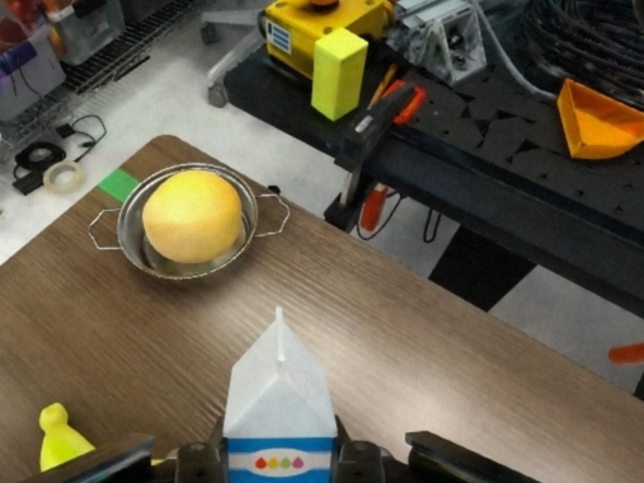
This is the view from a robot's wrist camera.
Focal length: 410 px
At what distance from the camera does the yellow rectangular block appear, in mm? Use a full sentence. The depth of the yellow rectangular block is 306 millimeters.
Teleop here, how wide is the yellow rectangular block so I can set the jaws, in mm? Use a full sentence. Side to side, the width of the yellow rectangular block is about 39 millimeters.
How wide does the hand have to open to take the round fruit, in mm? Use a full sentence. The physical width of the round fruit comes out to 65 millimeters.
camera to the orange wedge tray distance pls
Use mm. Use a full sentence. The distance from the camera to the orange wedge tray is 321 millimeters.
